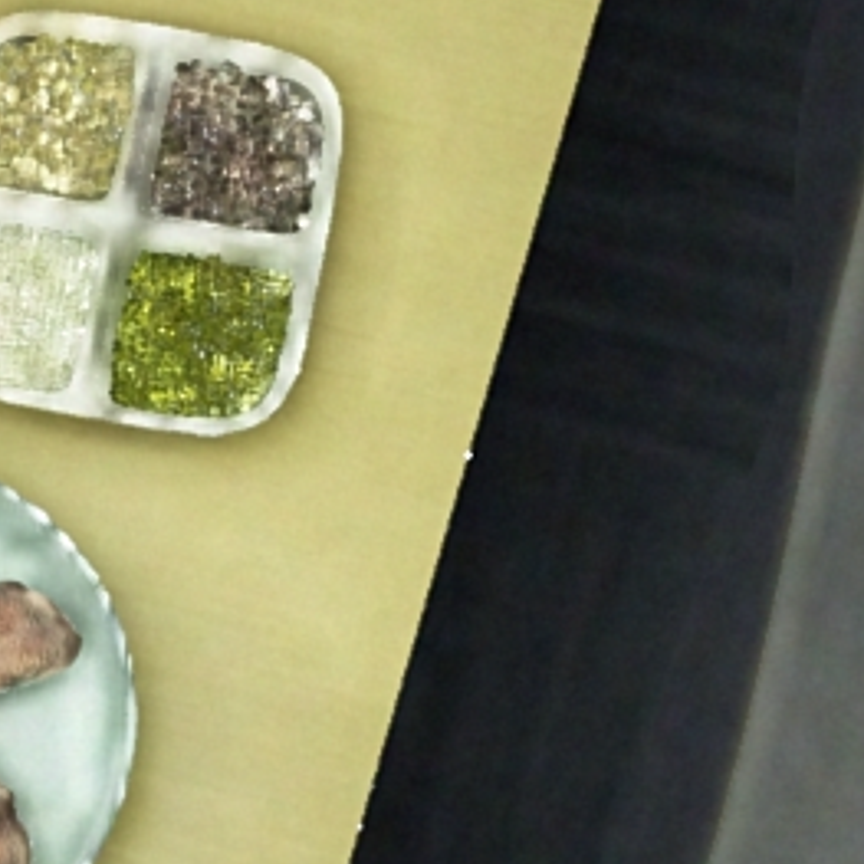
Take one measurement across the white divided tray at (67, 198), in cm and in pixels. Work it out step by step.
Physical size ≈ 16.3 cm
Edge pixels: (51, 410), (122, 20)
Apparent size = √((122 - 51)² + (410 - 20)²) = 396 px
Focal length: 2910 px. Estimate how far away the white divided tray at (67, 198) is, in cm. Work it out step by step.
Depth = focal length · physical size / apparent size = 2910 · 16.3 / 396 = 119.8 cm
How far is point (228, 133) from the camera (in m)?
1.155
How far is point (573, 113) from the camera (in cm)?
195.2
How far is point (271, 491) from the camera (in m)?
1.140
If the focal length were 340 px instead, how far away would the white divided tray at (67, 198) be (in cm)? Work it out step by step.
Depth = focal length · physical size / apparent size = 340 · 16.3 / 396 = 14.0 cm
